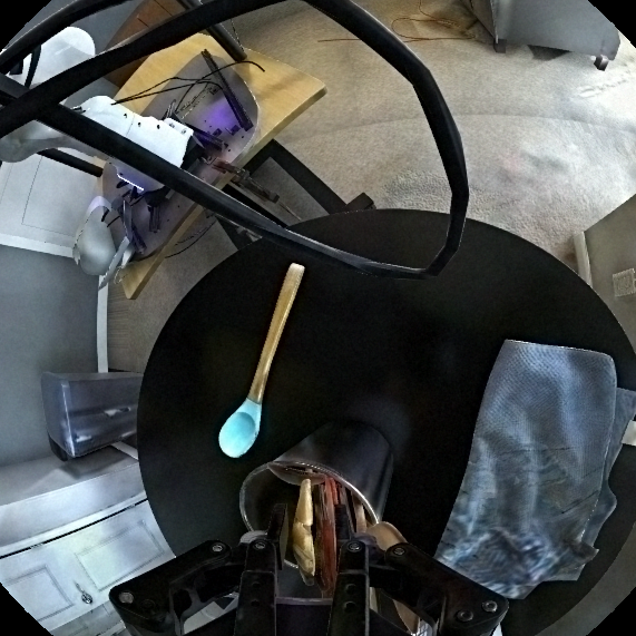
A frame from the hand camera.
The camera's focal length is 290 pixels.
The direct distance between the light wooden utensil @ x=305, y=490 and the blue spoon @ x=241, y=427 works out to 321 millimetres.
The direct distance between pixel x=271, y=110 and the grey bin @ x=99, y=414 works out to 1511 millimetres.
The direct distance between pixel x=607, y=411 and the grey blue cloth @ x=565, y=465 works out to 92 millimetres.
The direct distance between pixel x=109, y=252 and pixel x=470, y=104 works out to 1580 millimetres.
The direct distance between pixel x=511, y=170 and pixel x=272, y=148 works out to 1102 millimetres.
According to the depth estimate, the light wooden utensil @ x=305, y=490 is 133 millimetres from the camera.
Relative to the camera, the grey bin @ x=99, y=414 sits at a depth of 1106 millimetres.
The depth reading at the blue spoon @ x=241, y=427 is 421 millimetres.
